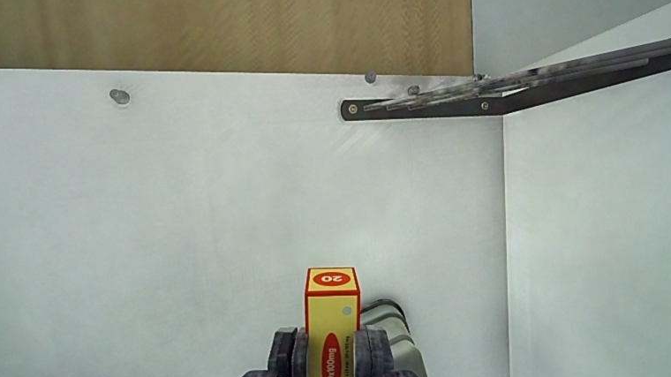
**Question:** Report the depth difference of the surface at (515, 265) with respect to the surface at (262, 229).
A. 2.1 inches
B. 1.2 inches
**Answer:** A. 2.1 inches

**Question:** I'm wondering how far the surface at (262, 229) is from the surface at (515, 265).
A. 11.0 inches
B. 23.1 inches
C. 5.3 inches
**Answer:** A. 11.0 inches

**Question:** camera to the surface at (85, 224) distance pls
A. 4.4 inches
B. 7.9 inches
C. 14.3 inches
**Answer:** B. 7.9 inches

**Question:** Compute the depth of the surface at (60, 294) in camera coordinates.
A. 16.0 inches
B. 7.8 inches
**Answer:** B. 7.8 inches

**Question:** How far is the surface at (170, 140) from me, looking through this camera?
A. 4.7 inches
B. 8.3 inches
C. 14.6 inches
D. 25.6 inches
**Answer:** B. 8.3 inches

**Question:** Where along the depth axis is the surface at (7, 359), counting from the camera?
A. 11.8 inches
B. 7.6 inches
**Answer:** B. 7.6 inches

**Question:** What's the spatial distance between the surface at (60, 294) and the surface at (85, 224)?
A. 1.1 inches
B. 2.3 inches
C. 0.5 inches
**Answer:** B. 2.3 inches

